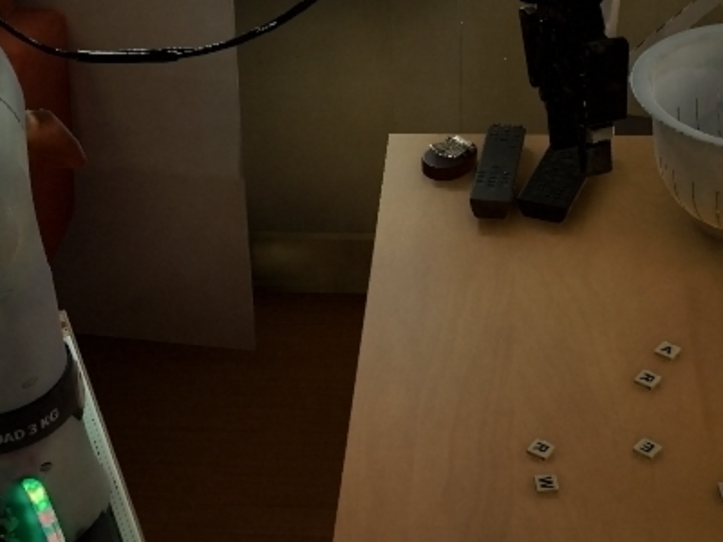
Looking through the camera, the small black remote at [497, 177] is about 5.3 feet away.
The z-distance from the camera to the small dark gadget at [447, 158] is 5.5 feet.
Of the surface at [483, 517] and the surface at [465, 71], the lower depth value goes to the surface at [483, 517].
